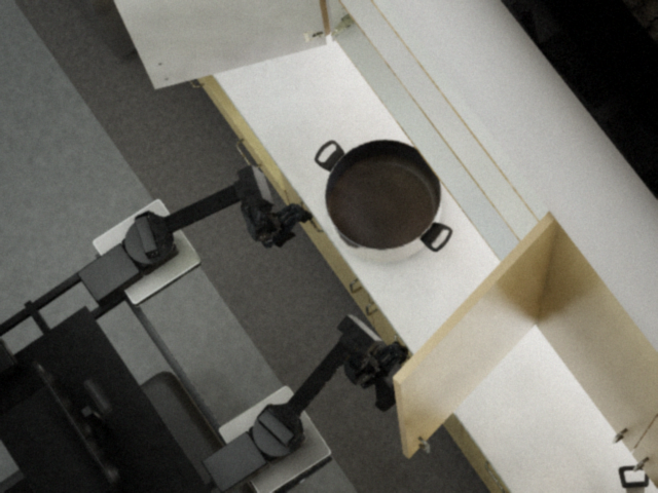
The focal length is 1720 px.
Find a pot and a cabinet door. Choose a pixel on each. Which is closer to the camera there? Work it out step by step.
Pot: at (394, 190), depth ≈ 455.1 cm
Cabinet door: at (506, 321), depth ≈ 368.0 cm
Comparison: 368.0 < 455.1
Closer: cabinet door
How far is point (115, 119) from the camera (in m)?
5.585
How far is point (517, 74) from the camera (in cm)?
283.3
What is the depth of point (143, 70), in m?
5.625
